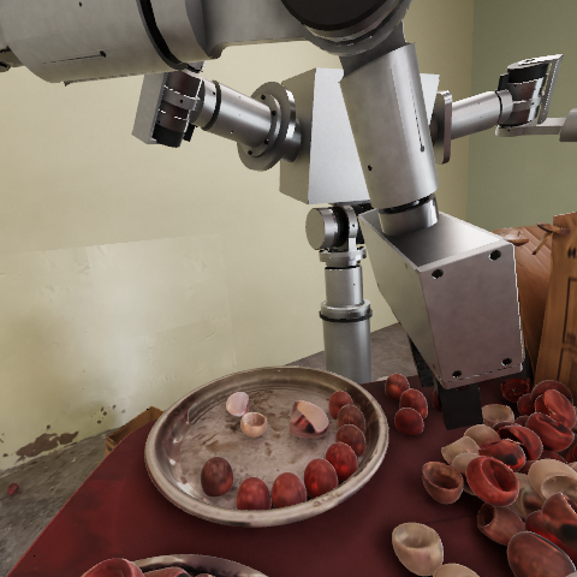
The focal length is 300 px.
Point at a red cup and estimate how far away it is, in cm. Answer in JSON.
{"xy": [487, 487], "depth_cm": 22.2}
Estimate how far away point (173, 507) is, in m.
0.275
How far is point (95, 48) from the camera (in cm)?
16.4
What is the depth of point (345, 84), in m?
0.173
